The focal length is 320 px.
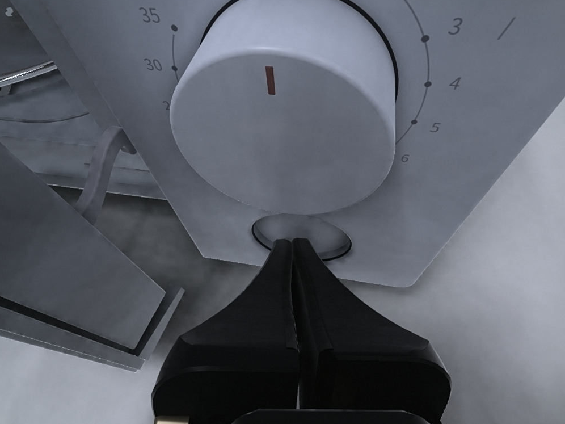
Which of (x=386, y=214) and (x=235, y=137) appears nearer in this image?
(x=235, y=137)

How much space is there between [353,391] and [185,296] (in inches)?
4.60

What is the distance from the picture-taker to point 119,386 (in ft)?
0.45

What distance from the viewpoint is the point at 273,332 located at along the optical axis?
0.06 m

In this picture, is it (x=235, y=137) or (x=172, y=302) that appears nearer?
(x=235, y=137)

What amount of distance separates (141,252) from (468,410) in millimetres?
166

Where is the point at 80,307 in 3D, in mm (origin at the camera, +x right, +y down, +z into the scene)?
(-53, 25, 84)

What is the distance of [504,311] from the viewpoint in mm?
143

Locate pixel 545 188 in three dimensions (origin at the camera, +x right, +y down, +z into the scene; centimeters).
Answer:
(15.0, -1.4, 18.0)

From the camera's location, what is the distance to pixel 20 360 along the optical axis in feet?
0.47

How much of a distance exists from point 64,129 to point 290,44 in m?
0.16

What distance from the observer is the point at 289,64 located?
0.129 feet

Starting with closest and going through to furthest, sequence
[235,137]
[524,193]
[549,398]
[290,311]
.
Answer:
[235,137], [290,311], [549,398], [524,193]

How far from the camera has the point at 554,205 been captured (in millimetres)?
173

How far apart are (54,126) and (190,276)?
0.10m

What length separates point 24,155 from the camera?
16.5cm

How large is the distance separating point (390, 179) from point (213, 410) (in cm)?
6.1

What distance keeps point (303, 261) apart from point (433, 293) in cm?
8.4

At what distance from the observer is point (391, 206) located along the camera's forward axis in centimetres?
8.6

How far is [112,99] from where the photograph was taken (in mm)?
72

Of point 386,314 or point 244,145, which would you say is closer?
point 244,145

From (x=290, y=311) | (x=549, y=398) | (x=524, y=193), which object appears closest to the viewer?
(x=290, y=311)

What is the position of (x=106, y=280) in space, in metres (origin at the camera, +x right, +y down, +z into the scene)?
(-0.050, 0.019, 0.090)
